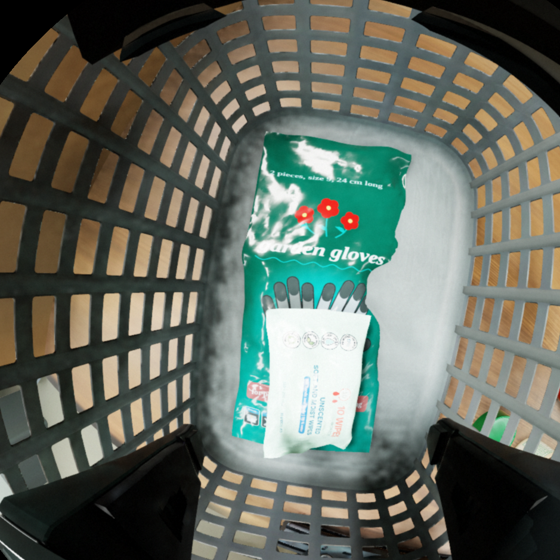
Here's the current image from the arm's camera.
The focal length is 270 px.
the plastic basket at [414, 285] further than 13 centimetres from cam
Yes.
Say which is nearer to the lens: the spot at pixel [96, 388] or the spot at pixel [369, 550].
The spot at pixel [96, 388].
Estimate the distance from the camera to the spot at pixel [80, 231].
Approximately 30.8 centimetres.
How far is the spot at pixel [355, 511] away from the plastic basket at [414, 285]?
Approximately 21.8 centimetres.
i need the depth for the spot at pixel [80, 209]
Approximately 10.1 centimetres.
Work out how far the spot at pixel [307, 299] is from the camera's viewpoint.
Approximately 22.6 centimetres.
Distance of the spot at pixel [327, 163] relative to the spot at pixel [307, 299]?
Approximately 12.3 centimetres.
